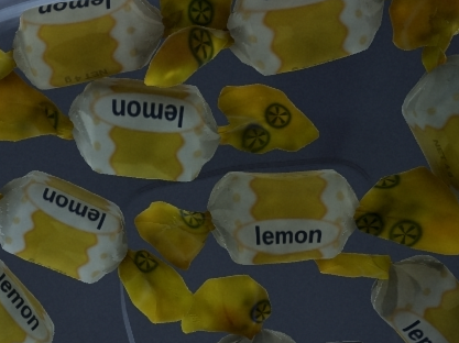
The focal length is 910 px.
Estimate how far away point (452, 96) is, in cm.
15.1
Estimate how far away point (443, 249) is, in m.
0.159
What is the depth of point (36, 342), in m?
0.170
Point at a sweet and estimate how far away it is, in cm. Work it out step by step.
Position in the image: (262, 44)
Edges: (160, 45), (381, 18)
Size in the image = √((381 − 160)² + (45 − 18)²) = 223 px
True size ≈ 3.8 cm
Distance from the camera = focal length × true size ÷ size in the image = 910 × 3.8 ÷ 223 = 15.5 cm
